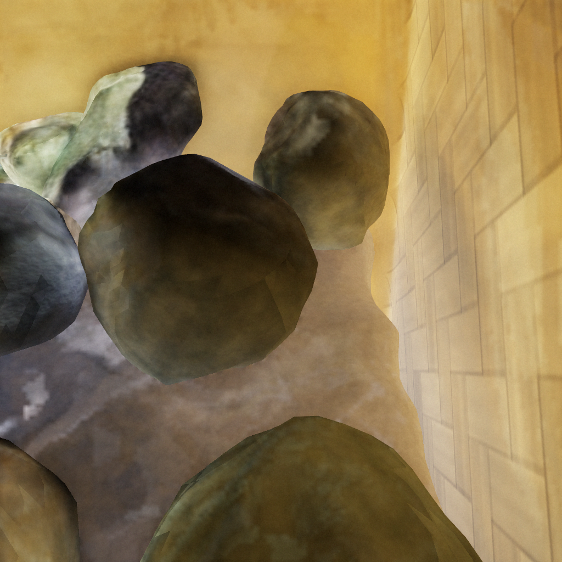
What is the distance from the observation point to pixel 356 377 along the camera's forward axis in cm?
16.9

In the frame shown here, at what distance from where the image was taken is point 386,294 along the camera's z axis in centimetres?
28.6

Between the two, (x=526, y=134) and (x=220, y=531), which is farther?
(x=526, y=134)

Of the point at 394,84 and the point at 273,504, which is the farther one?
the point at 394,84

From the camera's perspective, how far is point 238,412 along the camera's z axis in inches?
6.54

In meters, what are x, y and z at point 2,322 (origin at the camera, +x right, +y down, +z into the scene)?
(-0.077, 0.011, 0.145)

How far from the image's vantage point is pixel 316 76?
0.226m

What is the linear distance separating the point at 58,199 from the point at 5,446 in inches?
4.41

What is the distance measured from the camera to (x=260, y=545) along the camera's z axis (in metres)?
0.065

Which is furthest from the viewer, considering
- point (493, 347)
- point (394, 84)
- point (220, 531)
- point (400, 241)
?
point (400, 241)

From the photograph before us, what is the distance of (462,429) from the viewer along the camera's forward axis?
14.6cm

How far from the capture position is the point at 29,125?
20.6 centimetres

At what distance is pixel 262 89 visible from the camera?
23.1cm

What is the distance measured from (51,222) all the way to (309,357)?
0.309 feet

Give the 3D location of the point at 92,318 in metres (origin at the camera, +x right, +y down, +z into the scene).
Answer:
(-0.074, 0.015, 0.208)

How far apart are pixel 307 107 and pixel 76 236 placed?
94 mm

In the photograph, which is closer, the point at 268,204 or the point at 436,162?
the point at 268,204

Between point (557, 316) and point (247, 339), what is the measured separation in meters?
0.061

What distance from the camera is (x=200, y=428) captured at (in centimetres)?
16.1

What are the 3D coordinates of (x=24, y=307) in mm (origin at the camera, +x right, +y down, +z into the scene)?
(-72, 7, 149)

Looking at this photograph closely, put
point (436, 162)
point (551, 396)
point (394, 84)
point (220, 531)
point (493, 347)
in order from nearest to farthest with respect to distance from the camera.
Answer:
point (220, 531) < point (551, 396) < point (493, 347) < point (436, 162) < point (394, 84)

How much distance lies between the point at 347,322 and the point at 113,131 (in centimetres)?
11.2

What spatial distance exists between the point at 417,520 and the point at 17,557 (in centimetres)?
5.8
